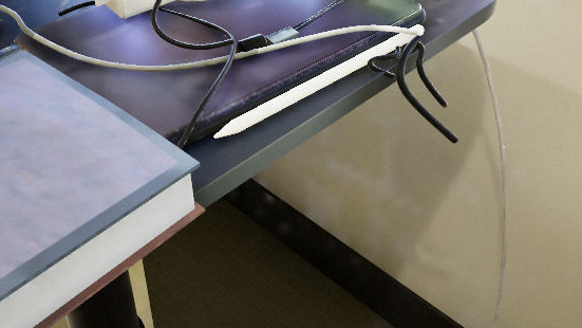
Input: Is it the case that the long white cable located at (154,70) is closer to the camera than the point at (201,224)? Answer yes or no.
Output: yes
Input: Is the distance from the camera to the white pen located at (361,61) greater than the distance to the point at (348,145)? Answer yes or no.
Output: no
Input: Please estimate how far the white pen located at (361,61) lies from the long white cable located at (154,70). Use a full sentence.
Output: A string stretched from the white pen located at (361,61) to the long white cable located at (154,70) would measure 14.8 cm.
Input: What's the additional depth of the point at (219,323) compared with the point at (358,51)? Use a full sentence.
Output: From the camera, the point at (219,323) is more distant than the point at (358,51) by 70.5 cm.
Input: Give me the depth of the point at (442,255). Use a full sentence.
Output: The point at (442,255) appears at a camera distance of 106.6 cm.
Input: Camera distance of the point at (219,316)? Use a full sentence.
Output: The point at (219,316) appears at a camera distance of 124.0 cm.
